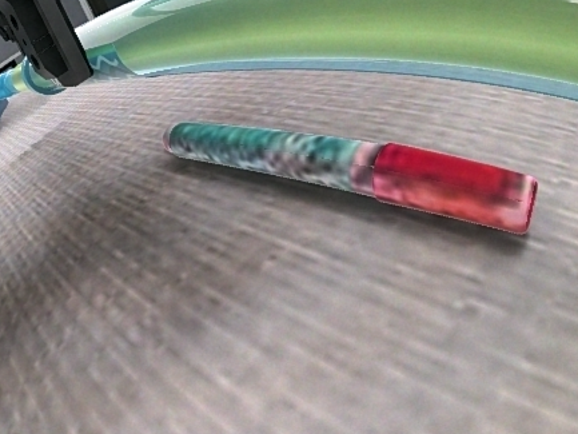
If I drew a straight line from point (23, 275) to point (192, 207), how long would it be, in cm? Roughly is fine. Answer in JSON. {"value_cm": 8}
What is the distance between the camera and point (331, 190), in cm? Roughly is fine. Answer in JSON. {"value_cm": 13}
Measured from the camera, is point (445, 409) farther than point (551, 159)? Answer in JSON. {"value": false}
Depth reading at point (23, 275), in cm? Roughly is fine. Answer in JSON. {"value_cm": 15}
camera to point (24, 15) distance pls
Answer in cm. Roughly is fine. Answer in JSON. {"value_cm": 10}
Is it point (192, 207) or point (547, 269) that's farther from the camera? Answer in JSON. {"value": "point (192, 207)"}
Point (547, 269) from point (24, 15), distance, in cm? Roughly is fine. Answer in JSON. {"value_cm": 16}
Estimate the real-world distance between point (445, 409) and point (551, 159). Answer in cm. Roughly is fine. Answer in JSON. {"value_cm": 9}
